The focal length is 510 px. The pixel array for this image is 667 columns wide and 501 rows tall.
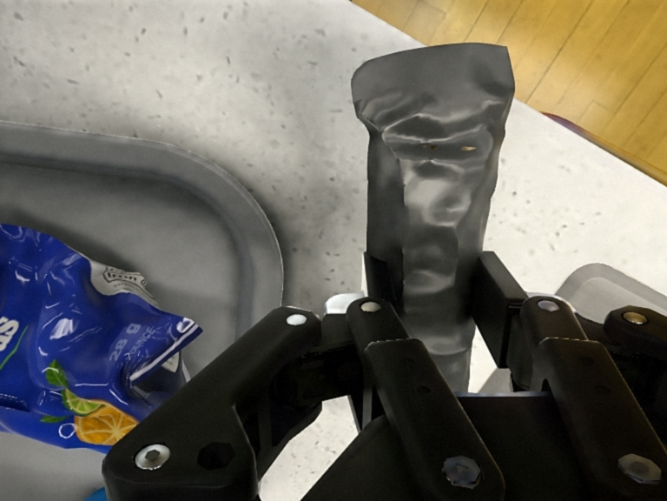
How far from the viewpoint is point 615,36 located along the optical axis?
38.89 inches

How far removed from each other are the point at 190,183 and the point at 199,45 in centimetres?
5.3

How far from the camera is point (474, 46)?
0.144m

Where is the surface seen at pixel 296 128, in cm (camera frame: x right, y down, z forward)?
(-1.5, -5.0, 20.9)

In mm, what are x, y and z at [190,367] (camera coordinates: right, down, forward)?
(-70, 57, 251)

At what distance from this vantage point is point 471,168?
0.144 metres

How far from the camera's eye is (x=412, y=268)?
15.4cm

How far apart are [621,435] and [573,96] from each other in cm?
110.3

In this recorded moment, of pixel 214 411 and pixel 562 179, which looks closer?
pixel 214 411

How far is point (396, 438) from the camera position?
8.5 cm

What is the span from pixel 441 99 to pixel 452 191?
26 mm

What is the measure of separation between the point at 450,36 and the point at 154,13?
90.6cm

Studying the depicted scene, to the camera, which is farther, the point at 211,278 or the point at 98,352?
the point at 211,278

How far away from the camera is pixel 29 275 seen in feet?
0.629

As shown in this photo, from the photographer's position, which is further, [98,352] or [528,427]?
[98,352]

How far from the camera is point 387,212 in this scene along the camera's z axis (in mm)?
150

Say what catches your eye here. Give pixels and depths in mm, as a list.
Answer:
- foil-wrapped bar (414, 223): 147 mm

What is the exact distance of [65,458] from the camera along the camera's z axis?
27.4cm
